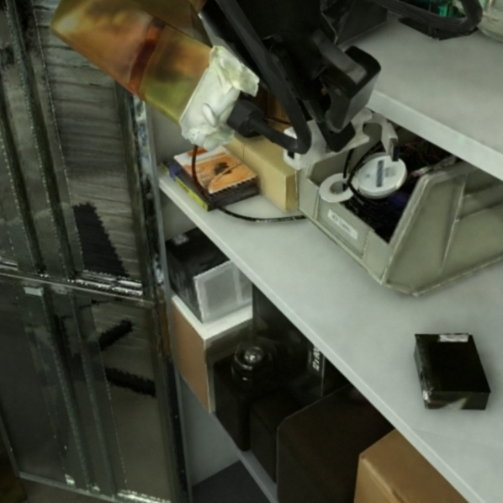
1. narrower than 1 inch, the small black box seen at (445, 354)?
No.
